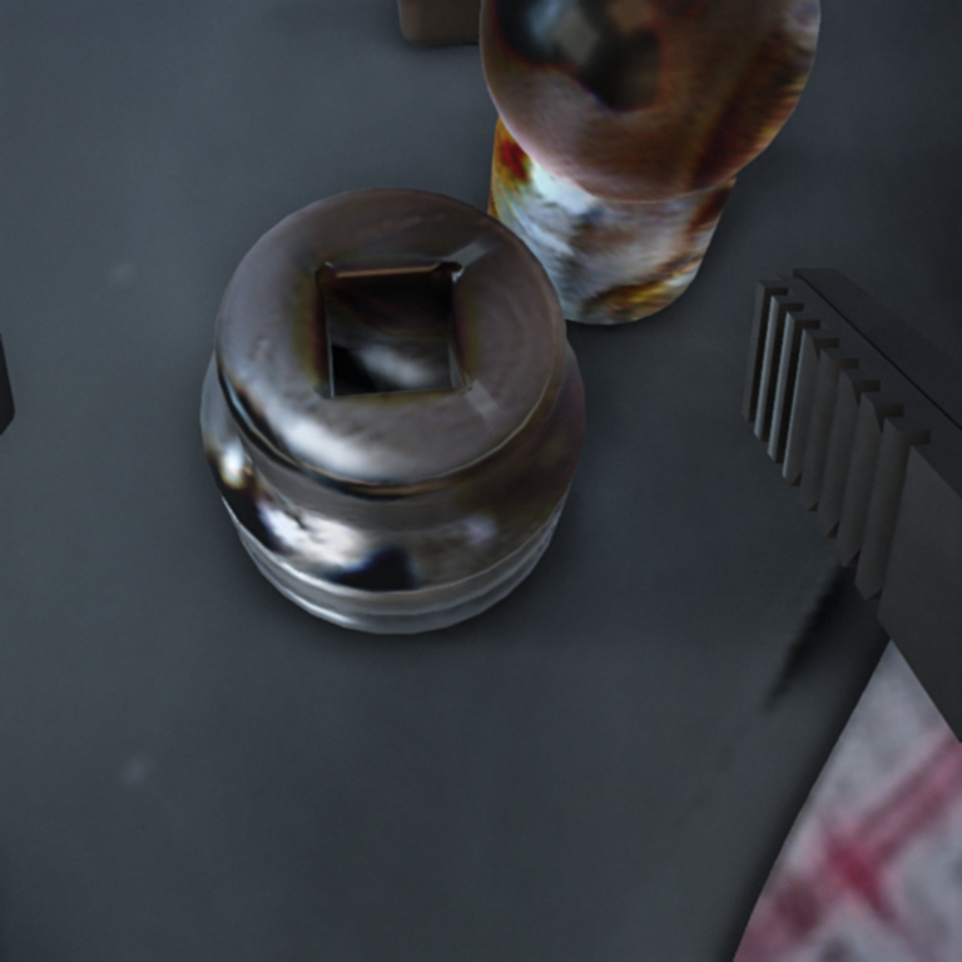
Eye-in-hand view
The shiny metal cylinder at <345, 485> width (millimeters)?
41
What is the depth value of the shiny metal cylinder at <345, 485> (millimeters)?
107
